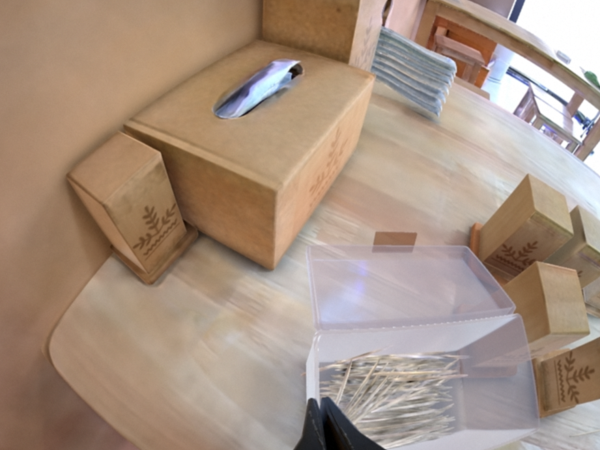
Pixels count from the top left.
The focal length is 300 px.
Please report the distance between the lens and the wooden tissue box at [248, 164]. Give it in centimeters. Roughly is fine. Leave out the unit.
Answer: 15
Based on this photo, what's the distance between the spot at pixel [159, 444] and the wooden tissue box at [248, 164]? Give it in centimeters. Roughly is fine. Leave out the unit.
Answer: 17
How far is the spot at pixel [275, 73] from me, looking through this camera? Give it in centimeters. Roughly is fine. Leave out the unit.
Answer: 19
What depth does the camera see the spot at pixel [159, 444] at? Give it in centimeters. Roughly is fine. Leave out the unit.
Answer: 13
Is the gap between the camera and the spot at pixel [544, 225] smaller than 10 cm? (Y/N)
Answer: N
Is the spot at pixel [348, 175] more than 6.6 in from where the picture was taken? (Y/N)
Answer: Y
